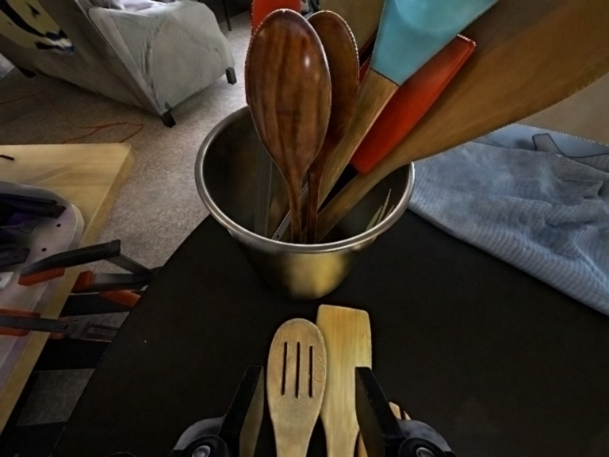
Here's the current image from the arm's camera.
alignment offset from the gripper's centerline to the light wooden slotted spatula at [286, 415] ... 18 millimeters to the left, 87 millimeters down.
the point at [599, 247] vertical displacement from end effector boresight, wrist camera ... 61 millimeters up.
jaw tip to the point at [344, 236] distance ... 210 millimeters.
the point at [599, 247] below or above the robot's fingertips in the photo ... Above.
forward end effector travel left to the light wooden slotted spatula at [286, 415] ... 100 millimeters.
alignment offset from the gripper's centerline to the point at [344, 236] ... 52 millimeters to the right, 77 millimeters up.
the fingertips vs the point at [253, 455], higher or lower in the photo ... Higher.
